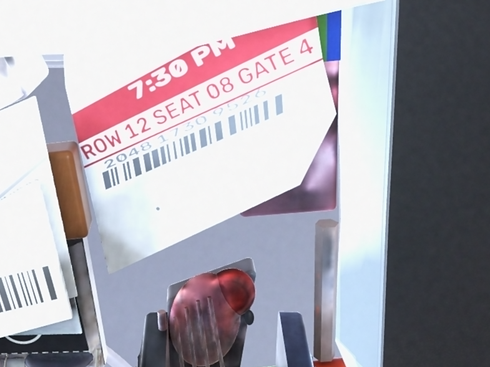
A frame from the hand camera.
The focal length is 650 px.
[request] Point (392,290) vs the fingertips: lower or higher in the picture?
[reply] higher
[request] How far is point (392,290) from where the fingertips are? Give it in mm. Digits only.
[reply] 159
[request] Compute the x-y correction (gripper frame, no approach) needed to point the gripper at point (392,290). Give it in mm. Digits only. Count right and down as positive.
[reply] 92, 48
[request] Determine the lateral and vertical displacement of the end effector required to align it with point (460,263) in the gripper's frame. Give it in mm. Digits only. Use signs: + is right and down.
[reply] 125, 33
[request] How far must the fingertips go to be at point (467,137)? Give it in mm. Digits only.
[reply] 170
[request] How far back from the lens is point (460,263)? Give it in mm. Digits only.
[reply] 325
